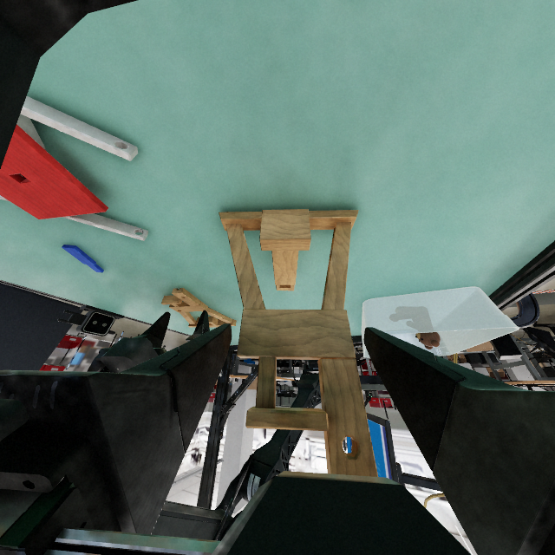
<question>distance camera the tray at pixel (94,135)</question>
<answer>111 mm</answer>
<question>Need depth of the seat at pixel (37,192) from the camera.</question>
<answer>135 mm</answer>
<question>Quick one: depth of the post at pixel (75,253)?</question>
<answer>220 mm</answer>
<question>Tell me the distance from the camera to the spot at pixel (338,140).</question>
<answer>117 mm</answer>
<question>At what distance from the camera does the spot at pixel (96,242) appear?</question>
<answer>209 mm</answer>
<question>The spot at pixel (117,351): more than 500 mm from the lens or not? True or false?</question>
<answer>false</answer>
<question>Check the photo: how much farther is the spot at pixel (352,334) than the spot at pixel (511,100)?</question>
<answer>433 mm</answer>
<question>How far away does the spot at pixel (67,141) sit from the point where this was shot?</question>
<answer>122 mm</answer>
